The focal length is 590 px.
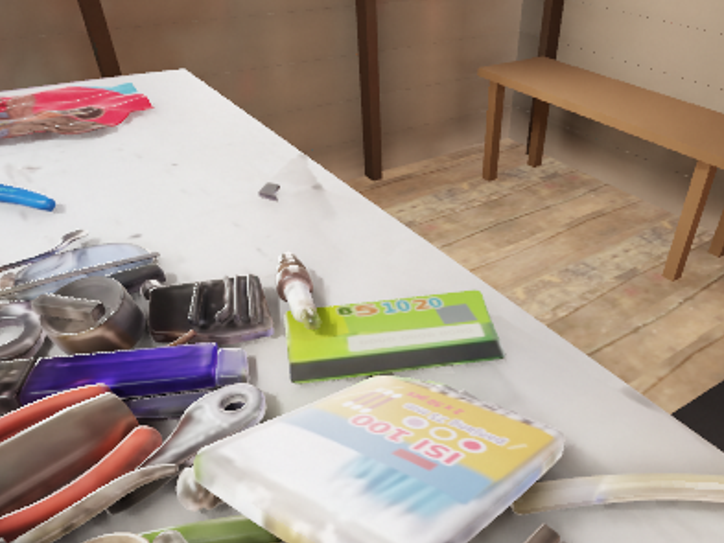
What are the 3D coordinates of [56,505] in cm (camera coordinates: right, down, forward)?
(-8.9, 7.0, 18.3)

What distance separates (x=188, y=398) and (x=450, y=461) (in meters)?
0.113

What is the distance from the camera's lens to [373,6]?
88.49 inches

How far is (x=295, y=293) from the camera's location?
269mm

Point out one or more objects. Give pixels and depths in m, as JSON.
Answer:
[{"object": "black plastic block", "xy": [221, 308], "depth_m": 0.271}, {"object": "flat square white packet", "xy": [371, 497], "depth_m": 0.144}, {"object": "short grey cylinder", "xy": [70, 324], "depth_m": 0.254}, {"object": "green plastic card", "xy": [349, 345], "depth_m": 0.255}]

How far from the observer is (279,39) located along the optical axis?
2.206 m

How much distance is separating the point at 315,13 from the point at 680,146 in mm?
1335

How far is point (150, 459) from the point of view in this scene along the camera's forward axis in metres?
0.201

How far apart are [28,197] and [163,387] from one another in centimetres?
19.8

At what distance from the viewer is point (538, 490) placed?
174mm

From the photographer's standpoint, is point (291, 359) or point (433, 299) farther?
point (433, 299)

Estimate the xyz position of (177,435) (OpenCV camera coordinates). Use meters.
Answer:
(-0.062, 0.057, 0.208)

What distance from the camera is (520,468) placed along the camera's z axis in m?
0.161

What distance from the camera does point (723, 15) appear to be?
1.899 metres

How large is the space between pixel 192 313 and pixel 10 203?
18.6cm

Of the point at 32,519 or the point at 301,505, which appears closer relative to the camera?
the point at 301,505

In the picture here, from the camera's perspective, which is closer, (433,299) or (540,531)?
(540,531)

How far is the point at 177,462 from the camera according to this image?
200 mm
